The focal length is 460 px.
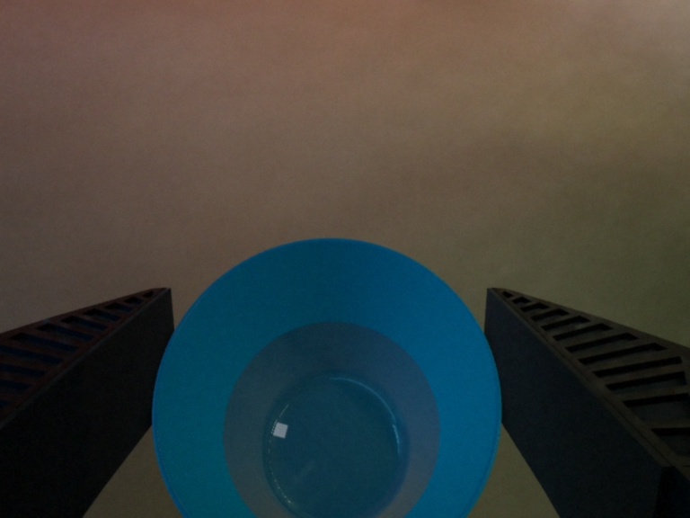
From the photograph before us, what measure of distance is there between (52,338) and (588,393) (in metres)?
0.09

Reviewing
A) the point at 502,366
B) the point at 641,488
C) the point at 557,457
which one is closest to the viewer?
the point at 641,488

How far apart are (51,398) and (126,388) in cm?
2.4

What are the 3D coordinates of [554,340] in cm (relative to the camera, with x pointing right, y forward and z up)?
(3.8, 8.4, -1.5)

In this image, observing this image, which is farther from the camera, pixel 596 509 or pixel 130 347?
pixel 130 347

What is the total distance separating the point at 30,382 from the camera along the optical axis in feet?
0.23

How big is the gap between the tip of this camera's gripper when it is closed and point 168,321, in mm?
41

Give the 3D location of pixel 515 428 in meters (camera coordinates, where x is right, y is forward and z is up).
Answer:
(0.035, 0.096, -0.035)

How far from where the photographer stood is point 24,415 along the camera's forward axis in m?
0.06

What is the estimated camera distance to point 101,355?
0.08 metres

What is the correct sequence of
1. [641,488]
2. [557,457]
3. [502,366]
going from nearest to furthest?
[641,488]
[557,457]
[502,366]

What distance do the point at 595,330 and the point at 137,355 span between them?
0.303 feet

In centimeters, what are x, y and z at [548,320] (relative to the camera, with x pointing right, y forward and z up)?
(4.1, 9.3, -1.2)

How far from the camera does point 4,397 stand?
6.5cm

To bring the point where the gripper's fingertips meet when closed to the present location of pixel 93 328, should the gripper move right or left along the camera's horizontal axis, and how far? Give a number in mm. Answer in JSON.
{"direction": "left", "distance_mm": 46}

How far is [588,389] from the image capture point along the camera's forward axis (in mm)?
67

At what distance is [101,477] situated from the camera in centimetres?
8.3

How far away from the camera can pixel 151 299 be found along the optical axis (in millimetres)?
105

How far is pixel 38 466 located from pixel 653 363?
9.5 centimetres

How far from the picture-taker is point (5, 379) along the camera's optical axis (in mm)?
70

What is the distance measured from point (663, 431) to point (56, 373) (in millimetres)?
86

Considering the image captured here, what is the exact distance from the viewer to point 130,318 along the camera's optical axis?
9.4 centimetres

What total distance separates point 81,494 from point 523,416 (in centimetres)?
8.0

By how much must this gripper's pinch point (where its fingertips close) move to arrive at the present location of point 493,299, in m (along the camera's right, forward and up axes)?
(0.039, -0.018, 0.008)

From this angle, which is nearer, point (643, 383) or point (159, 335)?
point (643, 383)

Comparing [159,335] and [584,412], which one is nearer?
[584,412]
